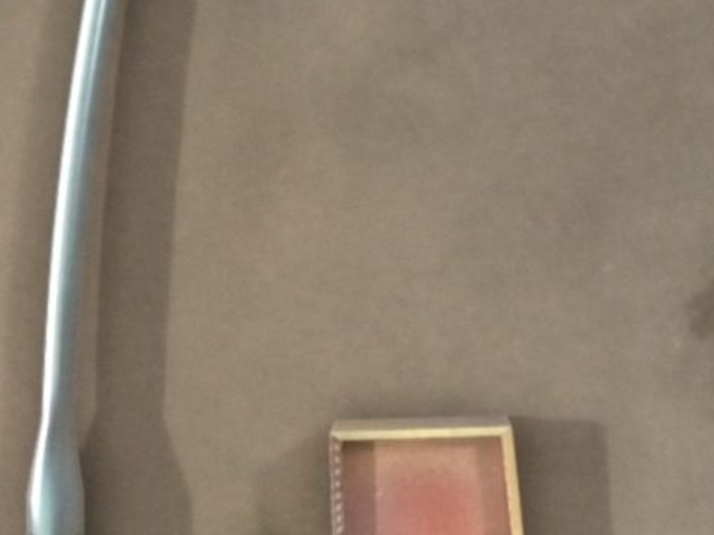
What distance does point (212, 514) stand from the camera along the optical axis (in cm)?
18.2

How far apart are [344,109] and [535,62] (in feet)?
0.14

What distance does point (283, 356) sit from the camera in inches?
7.07

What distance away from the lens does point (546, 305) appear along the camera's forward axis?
175 mm

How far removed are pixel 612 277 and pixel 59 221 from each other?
120 millimetres

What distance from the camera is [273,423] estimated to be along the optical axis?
0.591 ft

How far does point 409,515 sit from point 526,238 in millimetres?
65

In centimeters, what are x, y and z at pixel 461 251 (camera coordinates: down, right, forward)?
(-0.4, 2.2, 17.6)

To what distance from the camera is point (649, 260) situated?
0.17 meters

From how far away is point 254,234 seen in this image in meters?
0.18

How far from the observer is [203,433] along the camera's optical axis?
0.18 meters

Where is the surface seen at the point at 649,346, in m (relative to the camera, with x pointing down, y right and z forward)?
(0.017, 0.064, 0.173)

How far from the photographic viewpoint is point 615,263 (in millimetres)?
173
